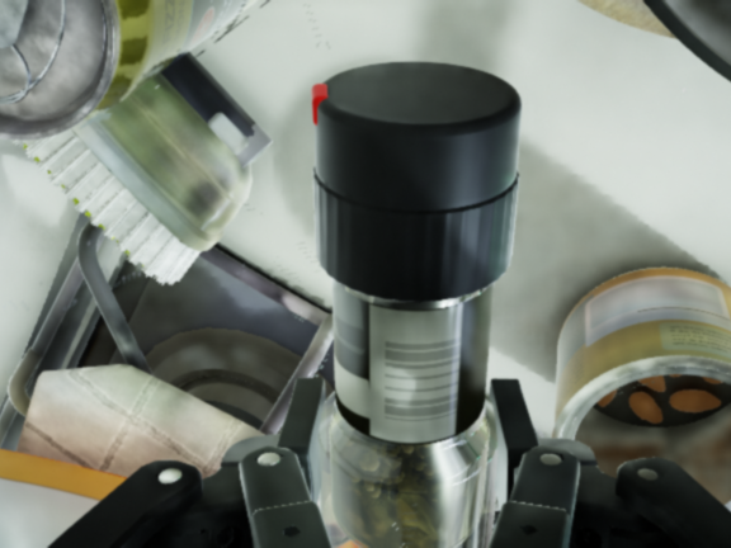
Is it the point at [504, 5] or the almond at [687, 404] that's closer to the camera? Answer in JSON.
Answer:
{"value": "point at [504, 5]"}
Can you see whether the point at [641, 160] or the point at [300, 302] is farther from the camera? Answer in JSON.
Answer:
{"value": "point at [300, 302]"}
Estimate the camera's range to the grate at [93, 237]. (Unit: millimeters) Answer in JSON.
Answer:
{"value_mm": 338}
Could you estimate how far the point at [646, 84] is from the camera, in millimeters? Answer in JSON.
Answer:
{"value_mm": 295}
